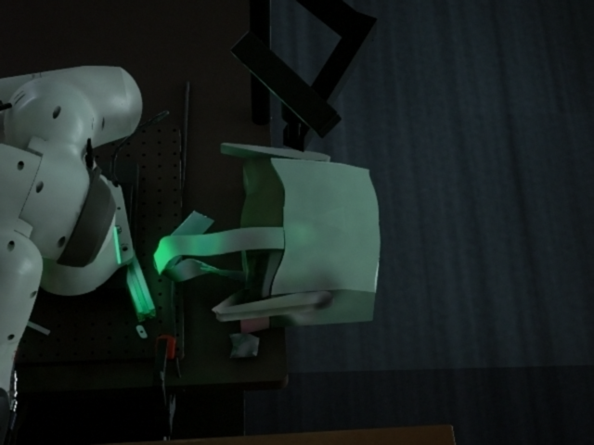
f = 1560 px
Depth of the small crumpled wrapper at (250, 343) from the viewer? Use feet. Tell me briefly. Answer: 7.6 feet from the camera.
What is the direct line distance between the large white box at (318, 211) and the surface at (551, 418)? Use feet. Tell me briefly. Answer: They're about 3.4 feet apart.
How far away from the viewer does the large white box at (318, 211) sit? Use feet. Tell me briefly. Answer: It's about 7.8 feet away.
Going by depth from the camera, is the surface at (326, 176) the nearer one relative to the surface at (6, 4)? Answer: yes
